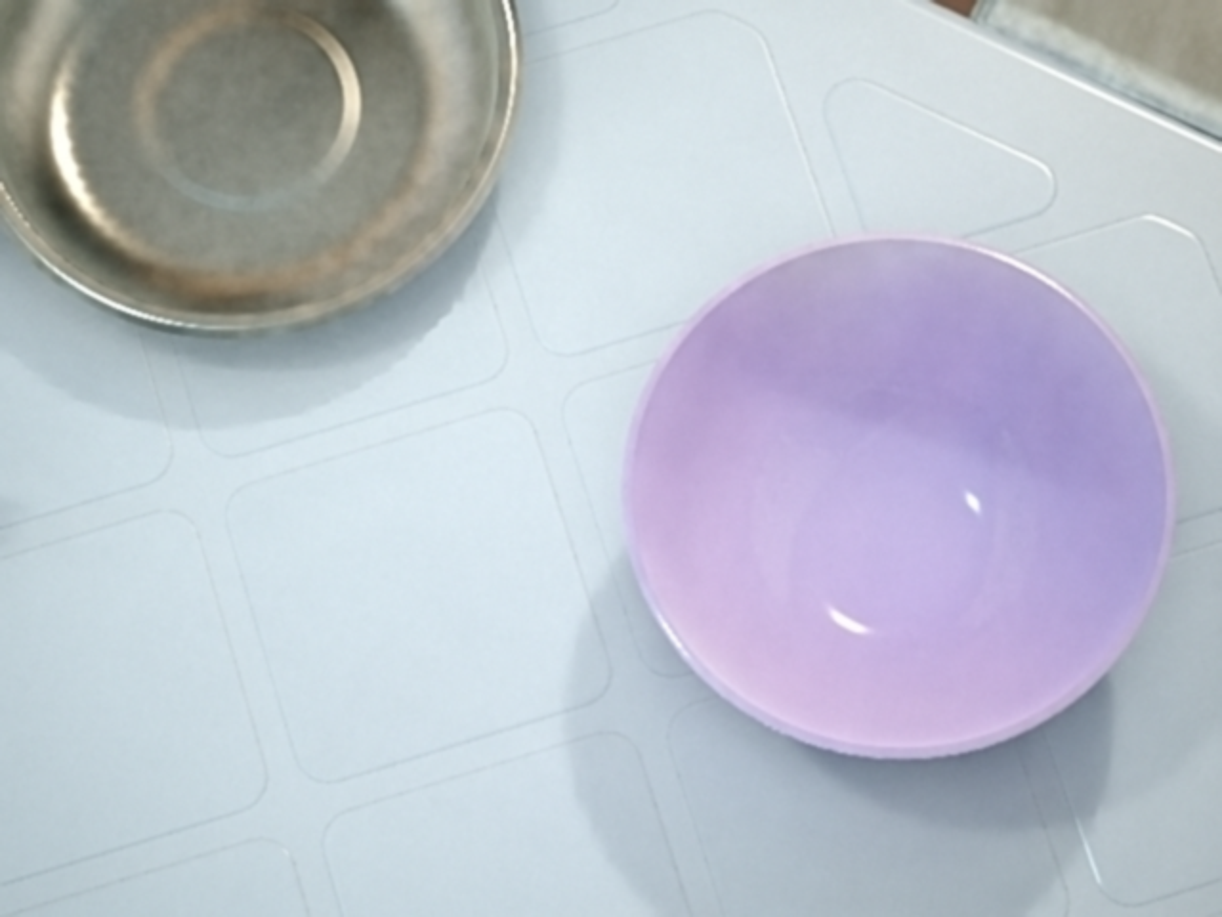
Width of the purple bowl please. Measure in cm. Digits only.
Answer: 15.2
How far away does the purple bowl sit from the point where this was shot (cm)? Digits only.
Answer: 119.7
